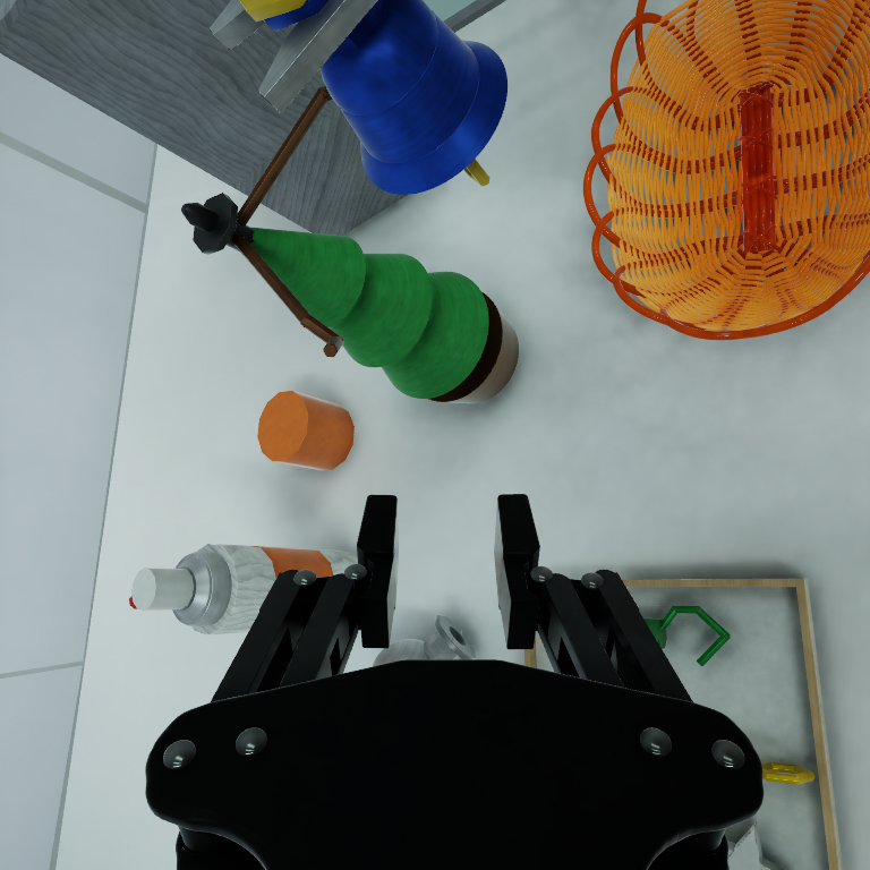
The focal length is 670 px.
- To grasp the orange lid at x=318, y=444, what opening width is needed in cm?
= 5.7
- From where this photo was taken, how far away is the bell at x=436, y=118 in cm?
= 14.8
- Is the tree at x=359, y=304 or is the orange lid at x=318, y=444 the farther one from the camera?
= orange lid
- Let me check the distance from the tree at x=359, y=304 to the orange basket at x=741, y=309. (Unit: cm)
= 15.8
